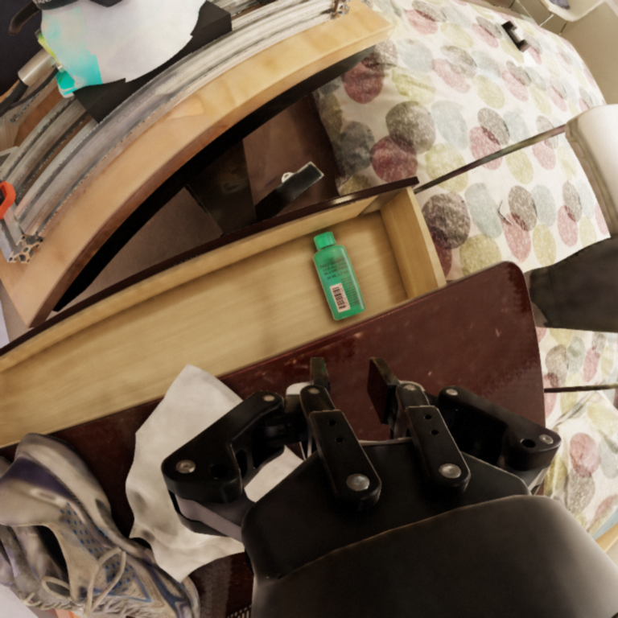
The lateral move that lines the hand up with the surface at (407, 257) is 9.9 cm right.
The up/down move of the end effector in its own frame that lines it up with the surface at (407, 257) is 5.7 cm up.
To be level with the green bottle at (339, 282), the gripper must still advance 17.3 cm.
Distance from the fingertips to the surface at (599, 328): 38.0 cm.
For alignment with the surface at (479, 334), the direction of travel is right.
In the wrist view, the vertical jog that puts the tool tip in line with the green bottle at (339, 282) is 2.8 cm up.
